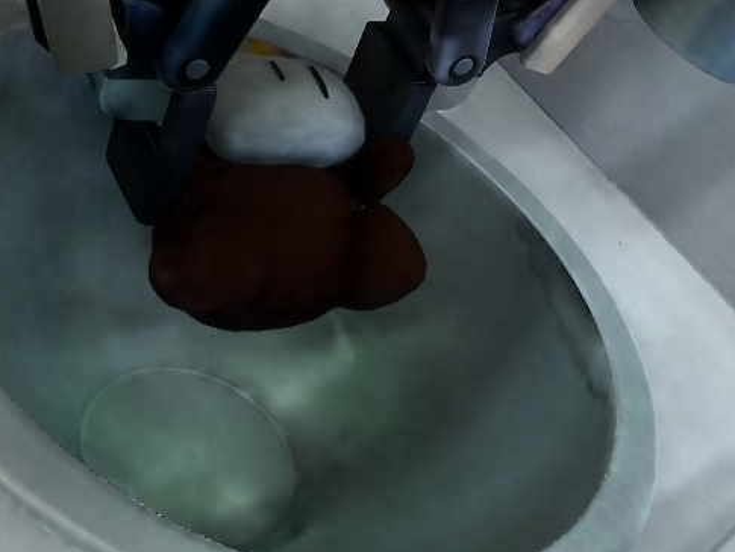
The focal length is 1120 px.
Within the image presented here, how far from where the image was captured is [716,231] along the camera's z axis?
0.294 meters

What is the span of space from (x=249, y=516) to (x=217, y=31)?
0.113 meters

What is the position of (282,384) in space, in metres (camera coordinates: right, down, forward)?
(-0.020, 0.027, 0.281)

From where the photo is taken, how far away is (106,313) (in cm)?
26.6

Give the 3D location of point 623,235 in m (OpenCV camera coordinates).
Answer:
(0.068, -0.011, 0.292)

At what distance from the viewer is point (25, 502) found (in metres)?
0.155

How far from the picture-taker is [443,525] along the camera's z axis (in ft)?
0.814

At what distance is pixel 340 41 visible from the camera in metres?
0.291

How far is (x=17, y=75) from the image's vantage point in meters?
0.235

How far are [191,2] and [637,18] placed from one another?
0.154 m

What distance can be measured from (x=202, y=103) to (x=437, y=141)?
8.8 cm

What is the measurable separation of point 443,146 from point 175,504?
106 millimetres

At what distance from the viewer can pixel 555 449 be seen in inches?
9.70

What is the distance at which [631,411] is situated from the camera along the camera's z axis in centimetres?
23.4

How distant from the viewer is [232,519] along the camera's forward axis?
0.250 metres

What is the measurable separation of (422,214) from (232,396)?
2.56 inches

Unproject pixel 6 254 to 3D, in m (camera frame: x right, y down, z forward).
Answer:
(-0.074, -0.005, 0.246)
